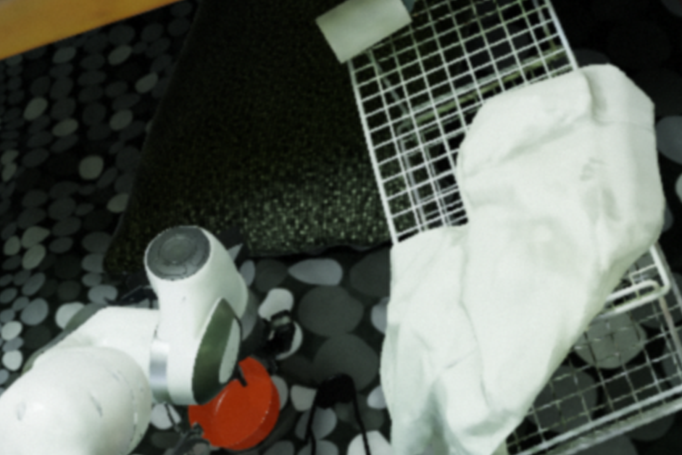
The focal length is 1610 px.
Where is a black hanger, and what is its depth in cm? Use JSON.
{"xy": [331, 396], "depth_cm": 197.7}
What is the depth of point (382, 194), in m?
1.74
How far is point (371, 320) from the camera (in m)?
2.04
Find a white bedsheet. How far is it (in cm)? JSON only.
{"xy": [582, 170], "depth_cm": 158.4}
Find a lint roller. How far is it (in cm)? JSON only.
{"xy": [386, 0], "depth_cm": 187.7}
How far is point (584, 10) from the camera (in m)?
2.40
